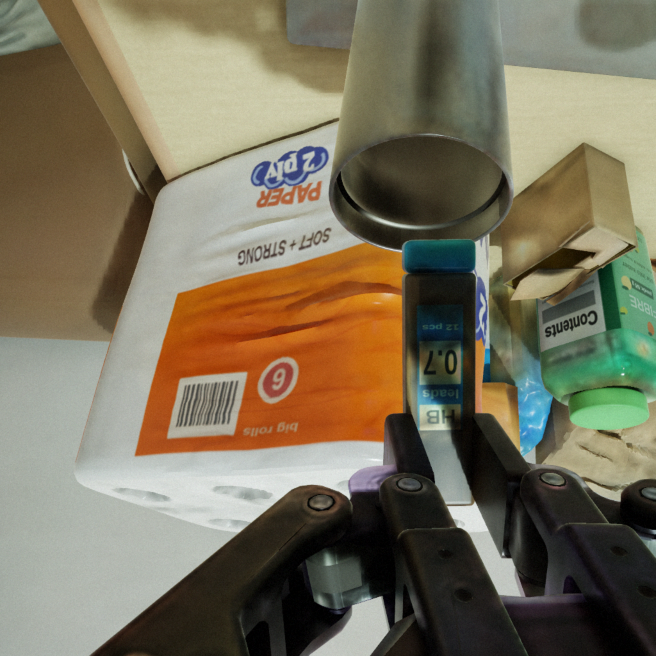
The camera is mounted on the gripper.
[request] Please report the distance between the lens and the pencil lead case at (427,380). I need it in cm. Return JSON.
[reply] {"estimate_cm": 16.1}
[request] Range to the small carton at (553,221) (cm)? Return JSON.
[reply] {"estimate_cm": 49.6}
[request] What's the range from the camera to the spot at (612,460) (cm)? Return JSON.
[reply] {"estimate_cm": 58.3}
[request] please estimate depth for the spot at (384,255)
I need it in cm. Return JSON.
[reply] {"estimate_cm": 40.9}
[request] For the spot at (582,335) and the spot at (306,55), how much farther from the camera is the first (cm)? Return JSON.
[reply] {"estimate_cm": 7.0}
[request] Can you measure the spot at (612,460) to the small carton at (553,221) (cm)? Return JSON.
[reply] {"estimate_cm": 25.4}
